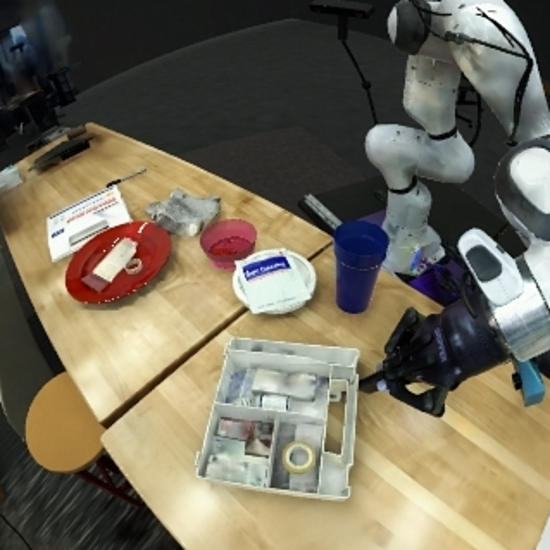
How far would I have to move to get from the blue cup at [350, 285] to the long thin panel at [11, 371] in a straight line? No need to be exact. 139cm
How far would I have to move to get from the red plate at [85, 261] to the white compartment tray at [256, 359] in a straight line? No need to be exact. 50cm
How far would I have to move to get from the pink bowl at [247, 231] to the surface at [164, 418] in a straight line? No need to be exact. 42cm
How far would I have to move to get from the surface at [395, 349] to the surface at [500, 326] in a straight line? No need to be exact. 14cm
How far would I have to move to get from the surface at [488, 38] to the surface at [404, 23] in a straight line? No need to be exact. 18cm
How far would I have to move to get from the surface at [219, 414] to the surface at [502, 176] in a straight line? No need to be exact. 47cm
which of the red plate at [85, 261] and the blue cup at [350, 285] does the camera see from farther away The red plate
